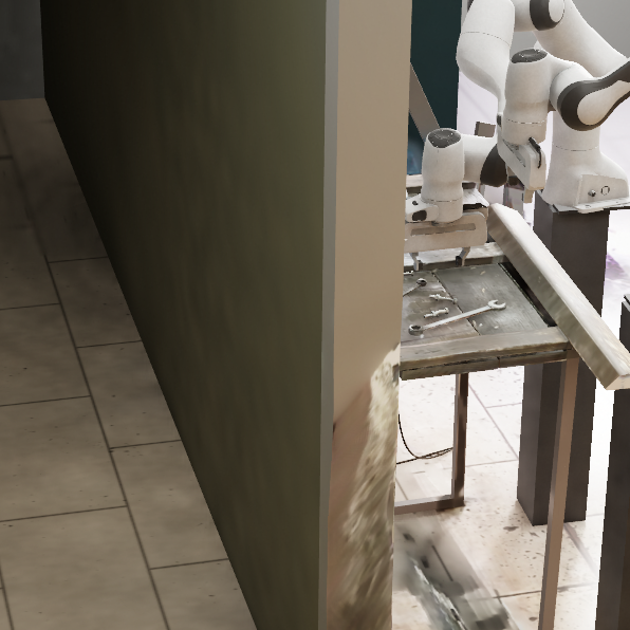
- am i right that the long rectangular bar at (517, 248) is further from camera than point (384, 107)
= Yes
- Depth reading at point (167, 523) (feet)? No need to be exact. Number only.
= 17
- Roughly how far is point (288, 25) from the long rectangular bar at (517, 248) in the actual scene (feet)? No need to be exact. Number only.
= 3
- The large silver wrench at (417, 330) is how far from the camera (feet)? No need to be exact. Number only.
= 14
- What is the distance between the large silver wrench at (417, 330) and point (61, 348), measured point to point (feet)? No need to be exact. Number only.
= 7
